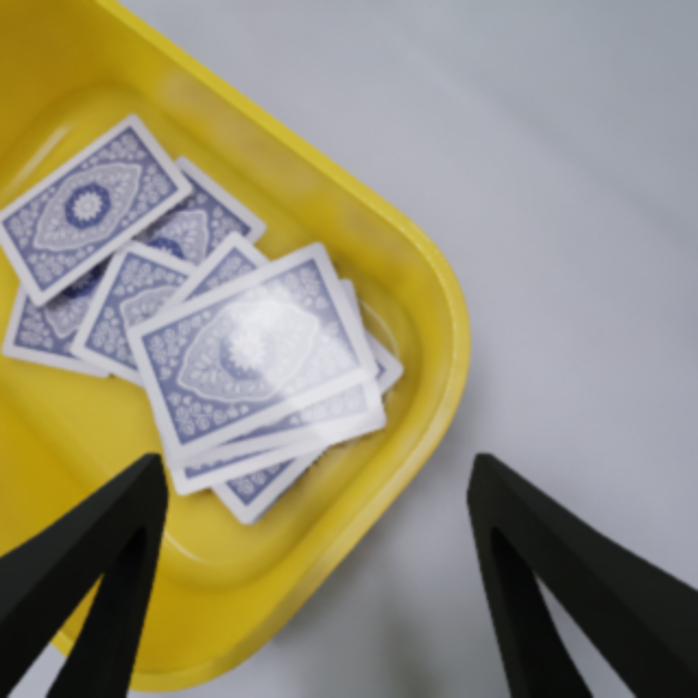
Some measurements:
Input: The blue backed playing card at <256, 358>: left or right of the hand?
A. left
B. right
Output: A
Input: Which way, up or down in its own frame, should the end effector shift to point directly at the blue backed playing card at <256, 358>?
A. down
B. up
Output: A
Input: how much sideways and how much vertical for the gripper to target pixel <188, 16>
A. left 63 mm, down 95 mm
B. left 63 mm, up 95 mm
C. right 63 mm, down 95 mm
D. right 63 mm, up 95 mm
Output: B
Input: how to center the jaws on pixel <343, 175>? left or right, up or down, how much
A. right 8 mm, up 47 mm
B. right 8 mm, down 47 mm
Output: A
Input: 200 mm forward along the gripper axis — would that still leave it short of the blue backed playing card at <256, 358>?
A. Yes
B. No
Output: B
